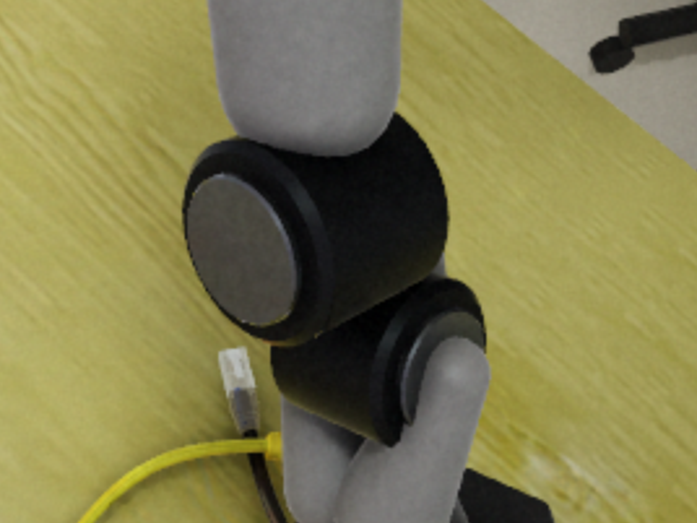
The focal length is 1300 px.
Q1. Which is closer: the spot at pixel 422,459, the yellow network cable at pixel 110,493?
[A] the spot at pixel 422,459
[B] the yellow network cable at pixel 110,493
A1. A

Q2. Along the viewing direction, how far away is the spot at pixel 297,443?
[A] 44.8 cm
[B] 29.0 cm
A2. A

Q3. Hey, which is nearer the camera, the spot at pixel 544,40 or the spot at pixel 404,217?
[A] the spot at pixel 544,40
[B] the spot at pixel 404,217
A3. B

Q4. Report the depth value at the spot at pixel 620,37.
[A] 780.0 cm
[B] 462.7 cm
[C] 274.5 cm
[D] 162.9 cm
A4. D

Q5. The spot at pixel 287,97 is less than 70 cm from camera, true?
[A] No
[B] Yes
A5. B

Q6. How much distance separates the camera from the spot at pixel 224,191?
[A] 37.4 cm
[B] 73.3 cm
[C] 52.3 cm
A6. A

